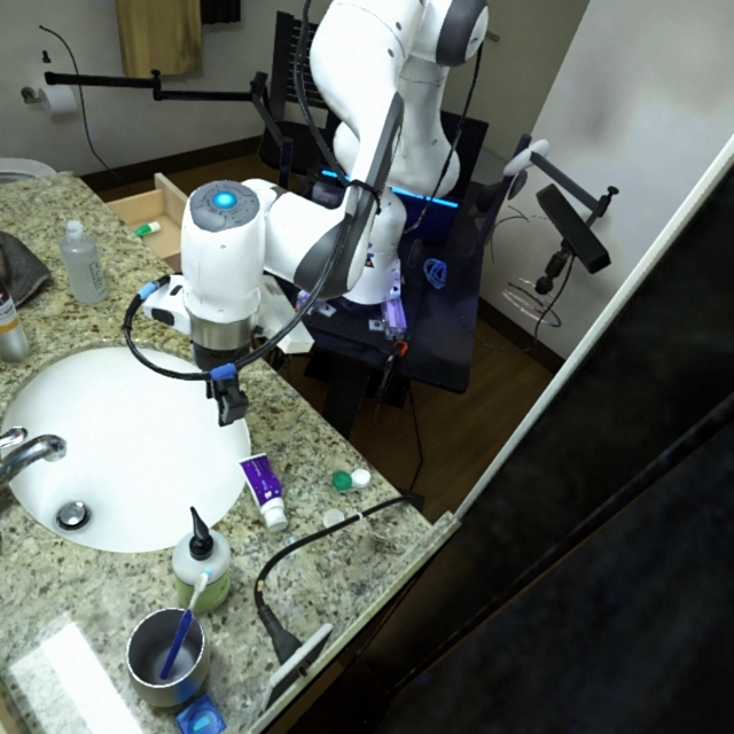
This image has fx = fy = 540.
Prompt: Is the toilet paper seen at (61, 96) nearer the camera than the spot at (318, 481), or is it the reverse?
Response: the spot at (318, 481)

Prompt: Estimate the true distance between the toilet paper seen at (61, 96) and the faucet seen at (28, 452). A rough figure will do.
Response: about 197 cm

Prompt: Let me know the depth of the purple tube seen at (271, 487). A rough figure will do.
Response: about 81 cm

